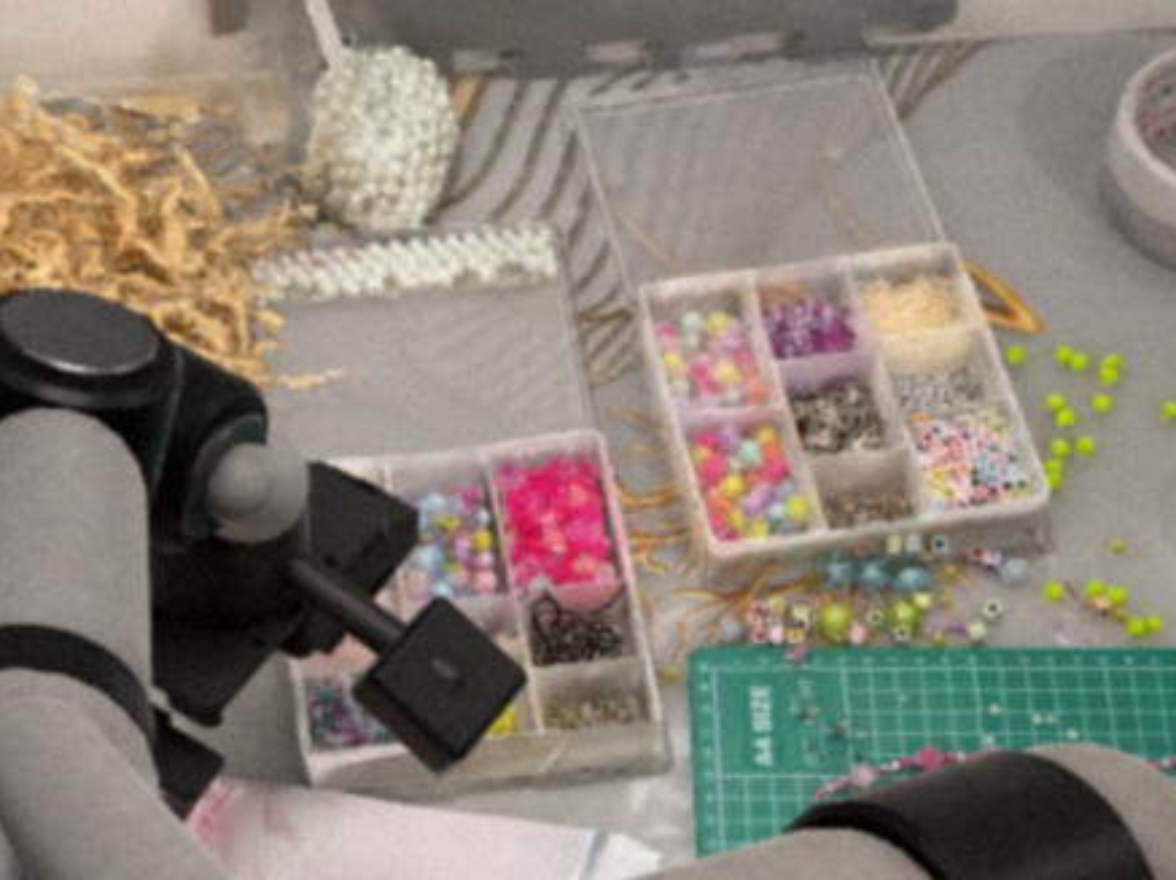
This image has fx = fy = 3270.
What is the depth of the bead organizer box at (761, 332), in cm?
138.6
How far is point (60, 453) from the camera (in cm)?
88.0
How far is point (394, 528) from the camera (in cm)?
112.2
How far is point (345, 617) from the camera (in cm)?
105.8
